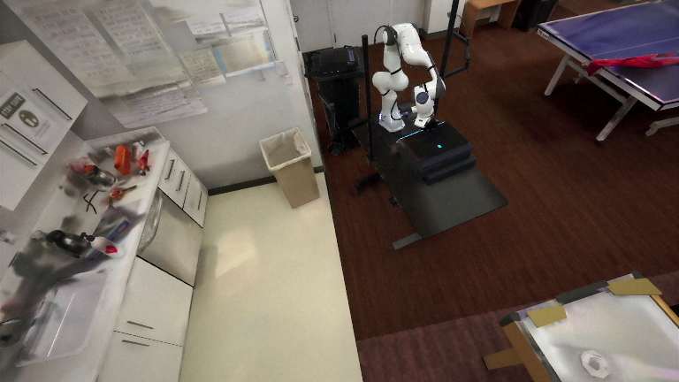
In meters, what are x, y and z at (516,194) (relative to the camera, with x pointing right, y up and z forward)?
(1.701, -0.038, 2.581)

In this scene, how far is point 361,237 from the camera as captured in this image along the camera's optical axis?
2.513 meters

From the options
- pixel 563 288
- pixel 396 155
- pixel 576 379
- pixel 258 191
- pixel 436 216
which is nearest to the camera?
pixel 576 379

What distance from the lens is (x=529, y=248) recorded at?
89.23 inches

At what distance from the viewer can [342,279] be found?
2296 millimetres

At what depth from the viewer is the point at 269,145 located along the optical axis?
8.284ft

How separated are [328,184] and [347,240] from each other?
2.347ft

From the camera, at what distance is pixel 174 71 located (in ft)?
6.374

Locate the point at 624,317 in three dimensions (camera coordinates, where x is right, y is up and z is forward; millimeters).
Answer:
(1341, -596, 1265)

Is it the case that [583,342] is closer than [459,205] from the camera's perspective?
Yes

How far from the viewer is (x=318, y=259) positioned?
7.979 feet

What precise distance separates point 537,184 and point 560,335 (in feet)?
5.894

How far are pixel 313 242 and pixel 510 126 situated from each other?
8.577ft

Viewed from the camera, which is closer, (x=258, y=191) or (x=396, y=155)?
(x=396, y=155)

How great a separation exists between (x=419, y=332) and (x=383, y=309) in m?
0.304

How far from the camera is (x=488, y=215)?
2.490 metres

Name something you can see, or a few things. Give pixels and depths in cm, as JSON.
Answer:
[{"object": "dark flat box", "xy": [445, 171], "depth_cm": 173.9}, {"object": "black flat rectangular box", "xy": [446, 134], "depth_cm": 179.7}, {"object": "red cloth", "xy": [594, 68], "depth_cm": 243.4}, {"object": "beige trash can", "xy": [293, 182], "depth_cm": 249.5}]

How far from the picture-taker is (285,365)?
1971 millimetres
